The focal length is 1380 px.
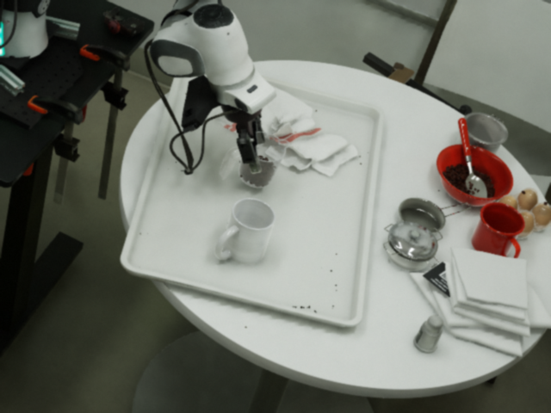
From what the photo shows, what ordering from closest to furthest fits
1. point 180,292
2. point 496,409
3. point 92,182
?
point 180,292
point 496,409
point 92,182

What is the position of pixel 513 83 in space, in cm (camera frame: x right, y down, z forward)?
(60.1, -31.0, 349.5)

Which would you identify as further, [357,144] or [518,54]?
[518,54]

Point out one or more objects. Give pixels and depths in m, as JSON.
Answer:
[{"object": "spice shaker", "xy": [426, 341], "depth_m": 2.498}, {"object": "red bowl", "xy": [480, 155], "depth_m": 2.895}, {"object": "red mug", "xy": [486, 236], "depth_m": 2.704}, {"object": "folded white cloths", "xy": [491, 269], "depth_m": 2.615}, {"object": "clear plastic cup", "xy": [257, 180], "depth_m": 2.670}, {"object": "white mug", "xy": [236, 242], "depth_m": 2.531}]

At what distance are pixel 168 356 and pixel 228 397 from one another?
7.04 inches

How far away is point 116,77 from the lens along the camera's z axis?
108.94 inches

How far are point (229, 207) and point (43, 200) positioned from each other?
0.510m

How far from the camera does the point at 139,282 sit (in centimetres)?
345.2

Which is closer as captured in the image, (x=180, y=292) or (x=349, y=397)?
(x=180, y=292)

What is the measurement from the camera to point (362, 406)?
331.7 centimetres

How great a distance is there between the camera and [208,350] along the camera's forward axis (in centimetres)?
332.9

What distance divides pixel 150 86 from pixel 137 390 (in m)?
1.117

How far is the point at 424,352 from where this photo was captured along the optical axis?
98.93 inches

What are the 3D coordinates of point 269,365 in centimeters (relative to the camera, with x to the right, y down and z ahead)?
(-1.1, 27.9, 242.9)

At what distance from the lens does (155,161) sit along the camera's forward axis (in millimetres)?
2674

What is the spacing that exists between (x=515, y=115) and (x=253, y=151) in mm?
1148

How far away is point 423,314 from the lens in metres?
2.587

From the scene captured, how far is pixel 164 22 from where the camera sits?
8.306 ft
